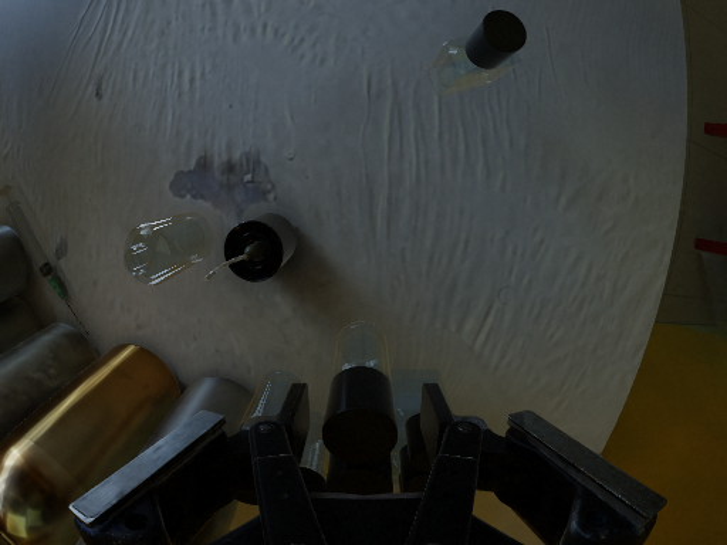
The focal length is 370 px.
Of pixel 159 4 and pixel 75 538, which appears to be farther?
pixel 159 4

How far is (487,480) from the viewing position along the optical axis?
101 mm

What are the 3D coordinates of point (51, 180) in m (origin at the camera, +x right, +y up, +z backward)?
(-0.237, 0.070, -0.205)

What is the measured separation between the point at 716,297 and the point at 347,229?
70.64 inches

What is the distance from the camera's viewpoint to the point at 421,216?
0.699 ft

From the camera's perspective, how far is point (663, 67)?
180 mm

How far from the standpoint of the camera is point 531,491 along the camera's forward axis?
96mm

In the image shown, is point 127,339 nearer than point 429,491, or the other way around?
point 429,491

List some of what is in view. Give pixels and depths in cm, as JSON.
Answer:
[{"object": "square bottle", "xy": [453, 65], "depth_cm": 14.6}, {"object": "black dropper cap", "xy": [259, 251], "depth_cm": 18.0}, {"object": "round bottle", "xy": [371, 351], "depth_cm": 19.0}]

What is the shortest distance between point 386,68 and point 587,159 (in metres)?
0.14

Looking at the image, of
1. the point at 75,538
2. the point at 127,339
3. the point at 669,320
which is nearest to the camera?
the point at 75,538

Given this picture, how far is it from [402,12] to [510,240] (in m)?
0.15

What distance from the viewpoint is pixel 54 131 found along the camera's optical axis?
19.5 cm

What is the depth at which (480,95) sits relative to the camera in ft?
0.64

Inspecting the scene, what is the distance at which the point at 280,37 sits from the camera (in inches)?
7.29

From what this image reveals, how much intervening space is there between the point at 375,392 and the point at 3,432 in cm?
22.5

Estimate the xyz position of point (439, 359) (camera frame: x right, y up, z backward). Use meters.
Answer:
(0.050, -0.058, -0.237)

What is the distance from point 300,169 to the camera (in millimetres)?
206
